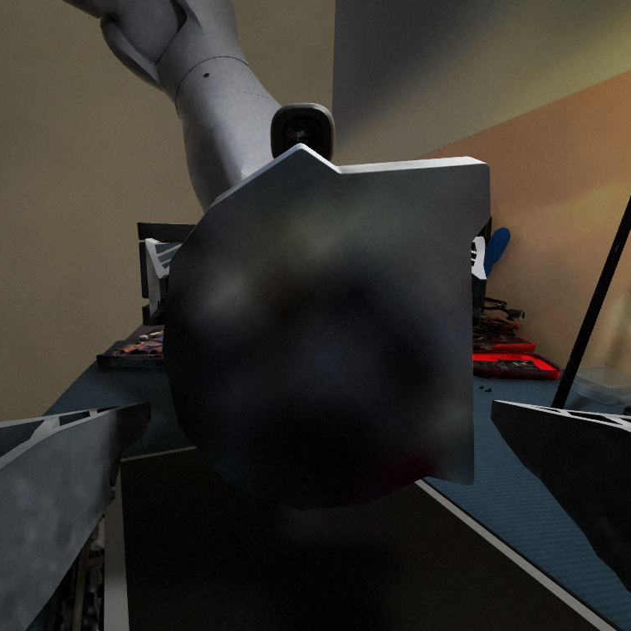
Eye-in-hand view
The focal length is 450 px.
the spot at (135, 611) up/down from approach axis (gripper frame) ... 0.12 m down
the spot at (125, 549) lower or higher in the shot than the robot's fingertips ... lower
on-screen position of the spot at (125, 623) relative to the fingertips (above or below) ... below
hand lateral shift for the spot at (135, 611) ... 0.07 m to the left
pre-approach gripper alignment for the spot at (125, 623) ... 0.07 m to the left and 0.12 m down
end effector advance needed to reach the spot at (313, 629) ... 0.06 m
